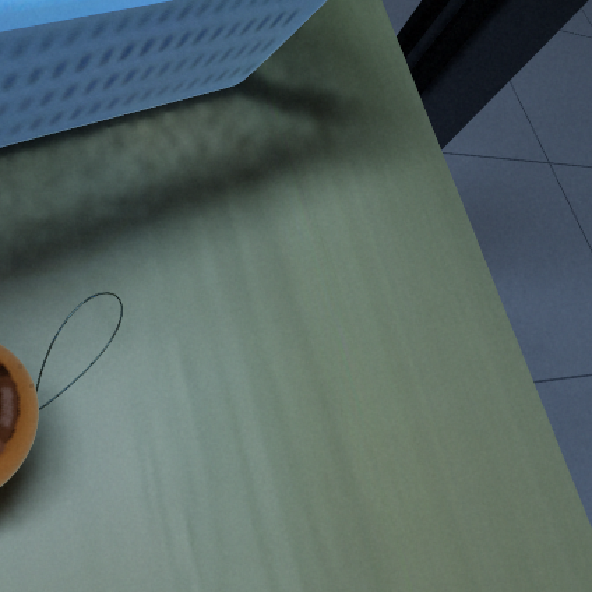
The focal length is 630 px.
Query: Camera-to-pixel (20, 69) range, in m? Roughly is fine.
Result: 0.18 meters.
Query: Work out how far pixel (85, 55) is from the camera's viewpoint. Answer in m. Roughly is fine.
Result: 0.19 meters.
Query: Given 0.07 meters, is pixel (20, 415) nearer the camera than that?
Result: Nope.
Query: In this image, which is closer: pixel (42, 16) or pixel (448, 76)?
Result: Pixel (42, 16).
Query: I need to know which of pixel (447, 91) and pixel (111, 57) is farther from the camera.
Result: Pixel (447, 91).
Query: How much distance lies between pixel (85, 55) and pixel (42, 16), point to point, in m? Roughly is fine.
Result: 0.06 meters.
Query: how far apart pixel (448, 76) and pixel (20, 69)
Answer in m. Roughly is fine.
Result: 0.62 meters.
